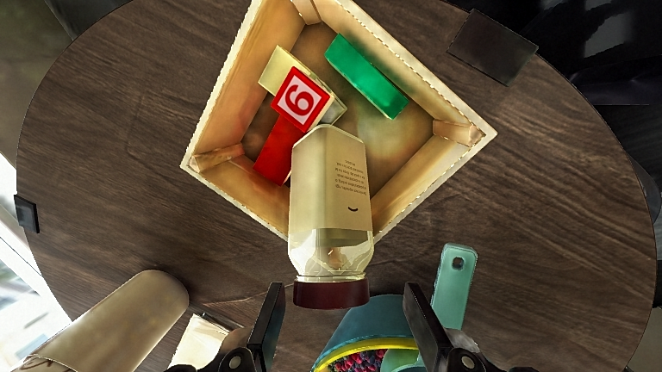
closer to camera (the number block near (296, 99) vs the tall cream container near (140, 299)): number block
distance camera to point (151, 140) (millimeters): 199
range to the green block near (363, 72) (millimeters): 122
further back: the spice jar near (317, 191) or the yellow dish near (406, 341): yellow dish
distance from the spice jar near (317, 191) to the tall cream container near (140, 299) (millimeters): 262
